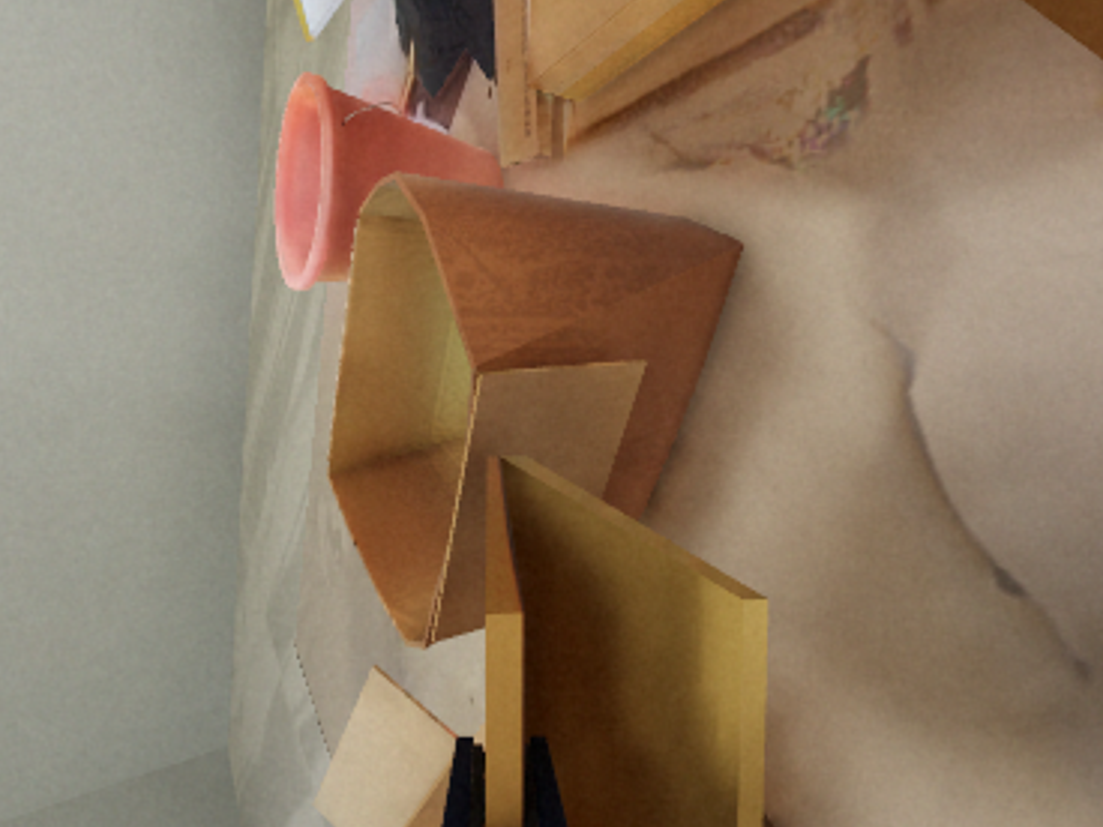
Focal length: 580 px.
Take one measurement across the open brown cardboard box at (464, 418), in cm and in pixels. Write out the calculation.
True size ≈ 34.6 cm
Endpoints: (335, 398), (668, 451)
Apparent size = √((668 - 335)² + (451 - 398)²) = 337 px
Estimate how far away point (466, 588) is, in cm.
41.6
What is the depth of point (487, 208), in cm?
40.2
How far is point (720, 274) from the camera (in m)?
0.500
